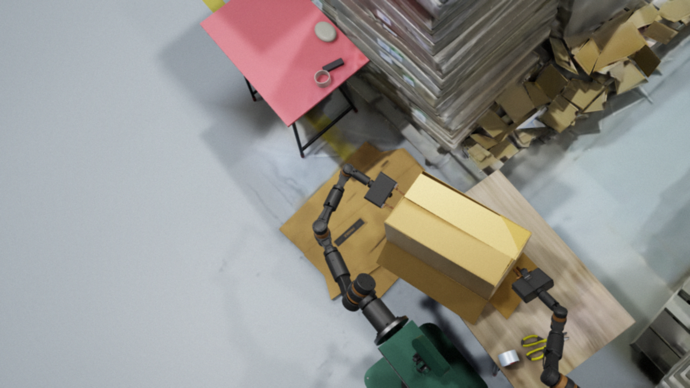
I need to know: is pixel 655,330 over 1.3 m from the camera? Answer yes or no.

Yes.

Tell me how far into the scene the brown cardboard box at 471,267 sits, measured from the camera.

Roughly 2.5 m from the viewpoint.

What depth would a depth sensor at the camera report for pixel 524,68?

Roughly 3.7 m from the viewpoint.

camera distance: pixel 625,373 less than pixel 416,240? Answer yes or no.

No.

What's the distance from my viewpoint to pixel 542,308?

Approximately 2.7 m.

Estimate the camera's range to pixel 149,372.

The depth is 3.6 m.

